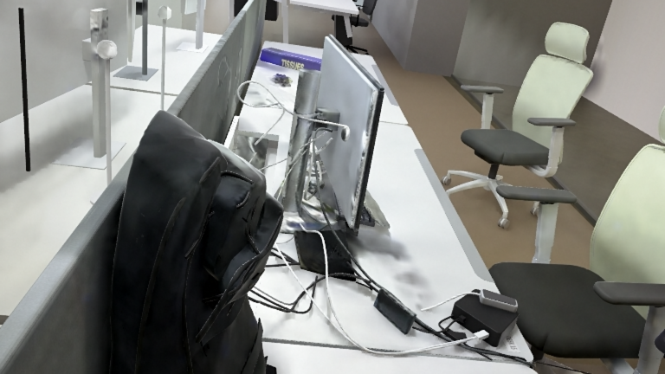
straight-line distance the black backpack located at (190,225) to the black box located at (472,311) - 0.79m
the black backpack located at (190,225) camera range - 0.69m
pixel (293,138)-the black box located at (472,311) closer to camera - the black box located at (472,311)
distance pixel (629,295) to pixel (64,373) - 1.46m
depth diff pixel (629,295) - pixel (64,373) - 0.96m
